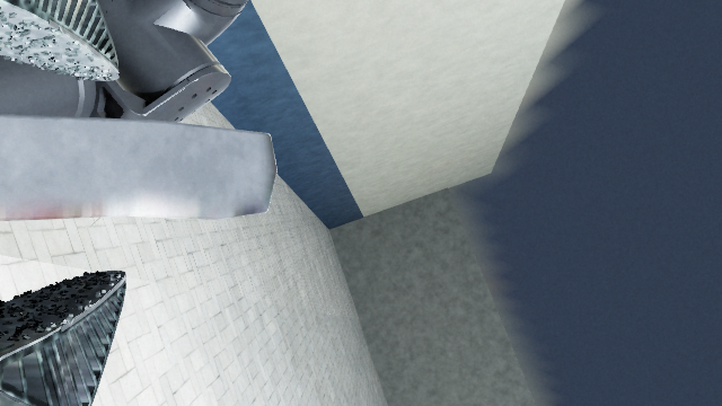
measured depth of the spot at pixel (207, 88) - 0.60 m
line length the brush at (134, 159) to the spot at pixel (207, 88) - 0.42 m
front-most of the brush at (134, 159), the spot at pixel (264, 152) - the brush at (134, 159)
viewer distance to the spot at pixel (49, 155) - 0.18 m
